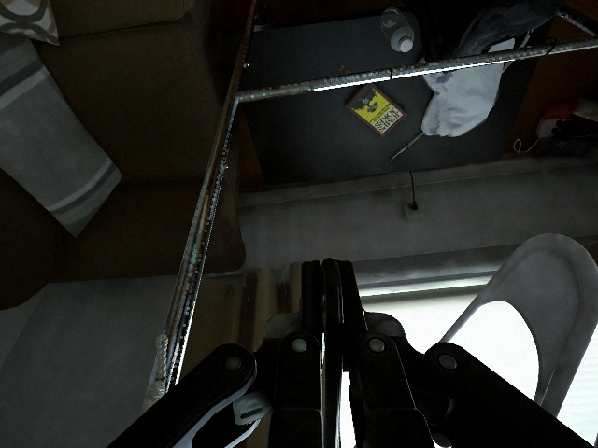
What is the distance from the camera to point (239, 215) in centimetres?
184.7

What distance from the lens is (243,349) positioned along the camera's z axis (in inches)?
3.83

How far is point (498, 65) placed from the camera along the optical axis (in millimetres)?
1005

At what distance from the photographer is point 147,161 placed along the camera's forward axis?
1.294 m

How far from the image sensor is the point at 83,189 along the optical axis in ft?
3.871

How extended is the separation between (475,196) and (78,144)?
5.544 feet

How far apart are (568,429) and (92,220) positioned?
1.486 m

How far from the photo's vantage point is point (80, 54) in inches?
38.92

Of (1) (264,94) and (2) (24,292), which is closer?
(1) (264,94)

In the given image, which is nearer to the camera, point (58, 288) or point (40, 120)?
point (40, 120)

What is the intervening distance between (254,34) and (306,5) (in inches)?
19.00

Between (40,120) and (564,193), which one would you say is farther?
(564,193)

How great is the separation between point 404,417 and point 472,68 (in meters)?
1.142

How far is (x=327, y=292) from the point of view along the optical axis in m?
0.113

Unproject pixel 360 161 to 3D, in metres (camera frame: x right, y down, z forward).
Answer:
(0.231, -0.238, 1.297)

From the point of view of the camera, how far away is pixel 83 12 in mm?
926

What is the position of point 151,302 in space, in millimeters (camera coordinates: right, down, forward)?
(-661, 355, 1544)

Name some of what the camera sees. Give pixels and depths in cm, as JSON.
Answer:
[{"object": "metal clothes rack", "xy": [180, 325], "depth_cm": 33.9}, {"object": "white rope", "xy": [159, 391], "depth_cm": 27.8}, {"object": "white coat hanger", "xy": [546, 265], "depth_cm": 13.8}, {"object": "clear plastic bottle", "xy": [391, 26], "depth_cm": 84.5}, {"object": "yellow soft cover book", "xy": [374, 101], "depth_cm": 110.3}]
